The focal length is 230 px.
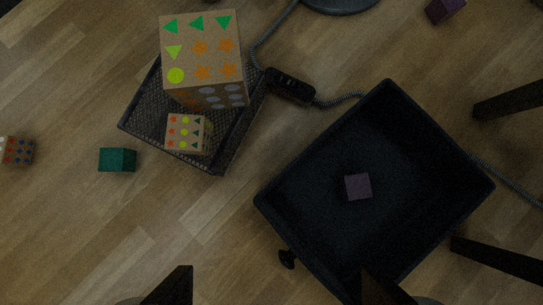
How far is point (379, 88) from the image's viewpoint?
20.8 cm

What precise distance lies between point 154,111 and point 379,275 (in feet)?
0.70

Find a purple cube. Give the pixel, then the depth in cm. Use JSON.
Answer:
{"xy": [359, 186], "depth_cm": 23.4}

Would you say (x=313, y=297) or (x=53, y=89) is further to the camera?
(x=53, y=89)

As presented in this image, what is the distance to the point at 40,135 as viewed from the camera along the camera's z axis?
0.896 feet

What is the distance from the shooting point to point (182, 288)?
0.10 meters

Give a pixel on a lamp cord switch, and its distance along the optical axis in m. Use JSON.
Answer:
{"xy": [305, 97], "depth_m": 0.263}

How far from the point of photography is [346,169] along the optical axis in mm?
260

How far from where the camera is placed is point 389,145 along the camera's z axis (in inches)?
10.32

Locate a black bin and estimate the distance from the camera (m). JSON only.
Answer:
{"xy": [398, 231], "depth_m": 0.243}

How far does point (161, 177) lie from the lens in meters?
0.27

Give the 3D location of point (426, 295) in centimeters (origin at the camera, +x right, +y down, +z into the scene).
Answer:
(17.0, 15.7, 25.6)

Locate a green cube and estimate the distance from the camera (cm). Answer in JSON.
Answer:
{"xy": [119, 162], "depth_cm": 24.4}

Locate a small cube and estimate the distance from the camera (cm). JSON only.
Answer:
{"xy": [22, 150], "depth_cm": 25.8}

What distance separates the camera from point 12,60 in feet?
0.93

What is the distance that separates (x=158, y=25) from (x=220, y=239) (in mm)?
272

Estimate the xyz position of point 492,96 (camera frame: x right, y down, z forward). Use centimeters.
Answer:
(26.9, -6.9, 28.4)

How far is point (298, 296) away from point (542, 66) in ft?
1.33

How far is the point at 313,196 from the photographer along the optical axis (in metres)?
0.26

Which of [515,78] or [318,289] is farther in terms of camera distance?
[515,78]

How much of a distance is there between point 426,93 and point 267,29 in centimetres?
20.8

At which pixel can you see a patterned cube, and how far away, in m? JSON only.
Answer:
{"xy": [200, 39], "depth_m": 0.164}
